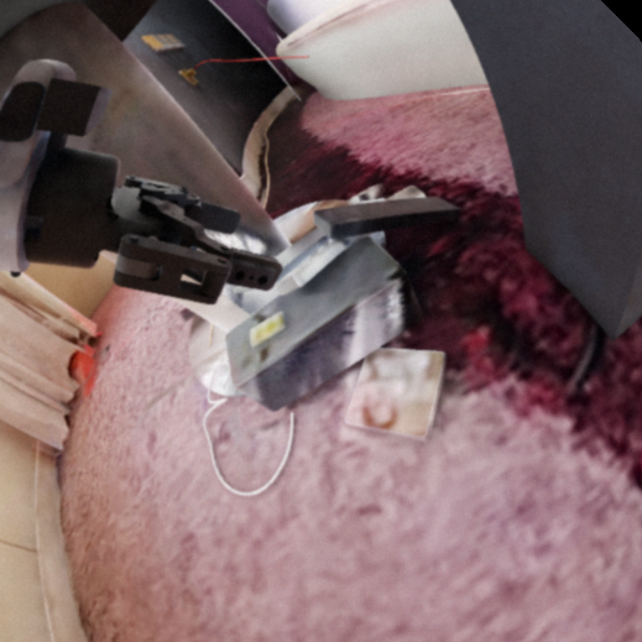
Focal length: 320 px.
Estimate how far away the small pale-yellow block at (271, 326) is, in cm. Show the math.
Actual span: about 4.2 cm
Edge pixels: (250, 340), (285, 318)
Span in pixels = sqrt((285 - 250)^2 + (340 - 318)^2) = 41 px
Distance = focal length * actual span / span in pixels = 320 * 4.2 / 41 = 32.8 cm
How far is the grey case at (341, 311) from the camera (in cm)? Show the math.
Actual span: about 19.3 cm
Edge pixels: (233, 384), (404, 270)
Span in pixels = sqrt((404 - 233)^2 + (384 - 270)^2) = 206 px
Distance = focal length * actual span / span in pixels = 320 * 19.3 / 206 = 30.0 cm
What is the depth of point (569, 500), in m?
0.15
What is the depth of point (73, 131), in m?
0.10
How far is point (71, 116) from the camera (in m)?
0.09
